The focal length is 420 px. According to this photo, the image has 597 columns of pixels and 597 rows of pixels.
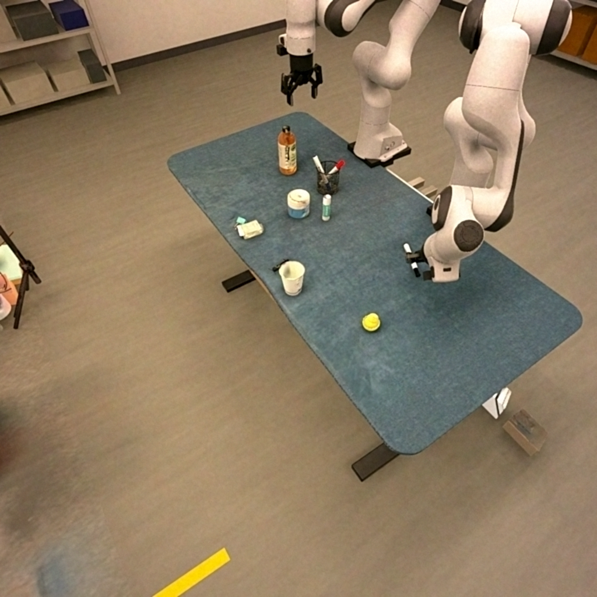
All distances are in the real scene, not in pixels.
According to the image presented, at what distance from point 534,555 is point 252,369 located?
128.3cm

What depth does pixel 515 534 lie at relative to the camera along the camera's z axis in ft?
4.99

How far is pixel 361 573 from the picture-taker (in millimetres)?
1456

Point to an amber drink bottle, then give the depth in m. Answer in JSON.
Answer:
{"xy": [286, 159], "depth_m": 1.633}

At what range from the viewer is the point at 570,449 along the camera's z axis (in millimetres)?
1711

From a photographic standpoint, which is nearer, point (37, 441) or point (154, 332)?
point (37, 441)

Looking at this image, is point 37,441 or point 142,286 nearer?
point 37,441

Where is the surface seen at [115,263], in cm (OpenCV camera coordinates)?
(-105.5, -20.4, 244.6)

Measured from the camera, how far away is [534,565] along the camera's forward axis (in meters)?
1.46

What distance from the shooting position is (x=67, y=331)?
2143 mm

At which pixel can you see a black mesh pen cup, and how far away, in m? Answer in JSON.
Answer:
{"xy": [322, 190], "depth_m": 1.618}

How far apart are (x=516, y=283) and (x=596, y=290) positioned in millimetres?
1296

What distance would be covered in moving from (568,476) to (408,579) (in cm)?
75.1

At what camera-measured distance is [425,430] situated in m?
1.01

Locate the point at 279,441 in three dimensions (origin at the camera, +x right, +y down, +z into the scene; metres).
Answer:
(-0.079, 0.592, 1.759)

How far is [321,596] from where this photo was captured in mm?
1419

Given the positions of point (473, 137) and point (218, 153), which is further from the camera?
point (218, 153)

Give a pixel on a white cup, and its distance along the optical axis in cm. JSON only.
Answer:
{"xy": [287, 274], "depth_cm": 129.3}

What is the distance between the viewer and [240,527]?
1557 mm

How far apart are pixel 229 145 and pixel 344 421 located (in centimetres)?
129.1
